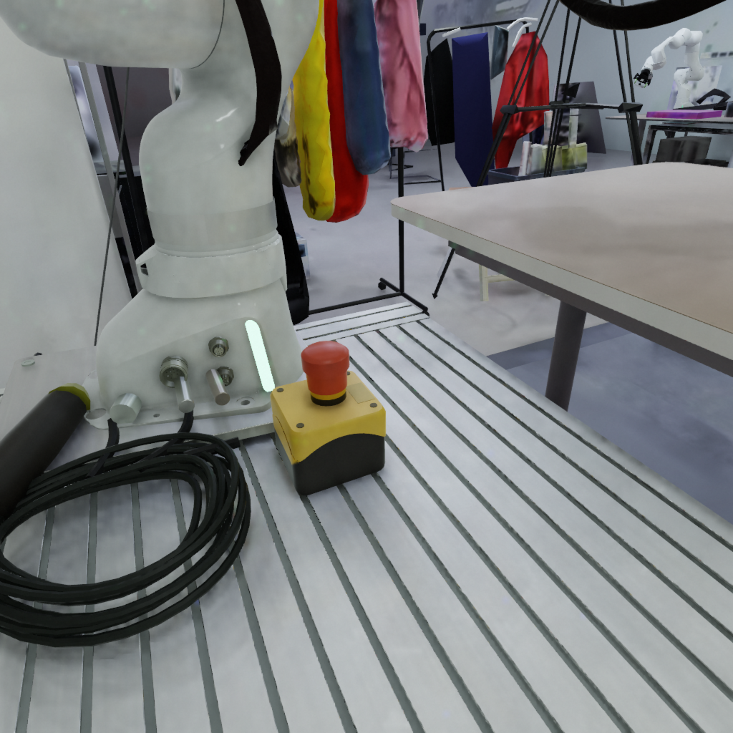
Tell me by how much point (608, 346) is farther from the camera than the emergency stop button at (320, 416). By about 179.6 cm.
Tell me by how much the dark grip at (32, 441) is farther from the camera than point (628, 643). By about 10.4 cm.
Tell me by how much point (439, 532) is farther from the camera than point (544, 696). By about 9.7 cm.
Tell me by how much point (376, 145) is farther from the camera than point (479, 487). By about 139.8 cm.
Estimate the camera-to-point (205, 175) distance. I'd estimate 39.3 cm.
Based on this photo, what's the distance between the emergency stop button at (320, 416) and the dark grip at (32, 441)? Roughly 22.3 cm.
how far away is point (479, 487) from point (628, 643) The distance is about 13.9 cm.
